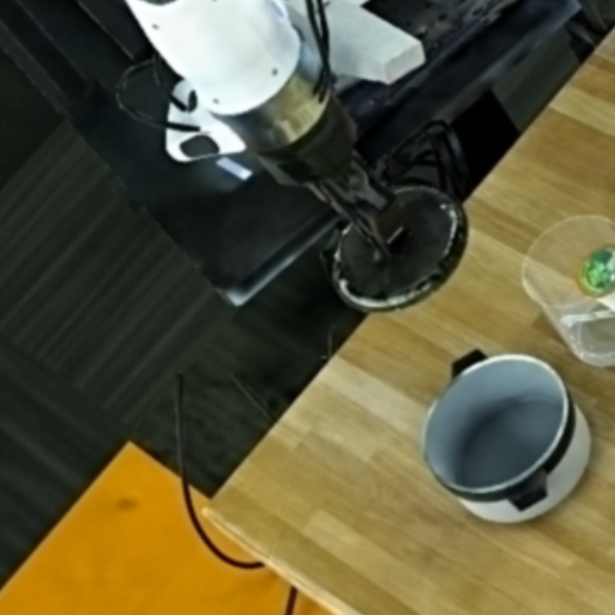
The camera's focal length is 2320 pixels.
In this picture, how far from the camera is the pot located at (x=531, y=441) (metres)?
1.87
In this picture, how far from the camera is the surface at (x=257, y=425) (metres)?
3.07
In this picture, how far from the camera is the surface at (x=136, y=442) (metres)?
3.16
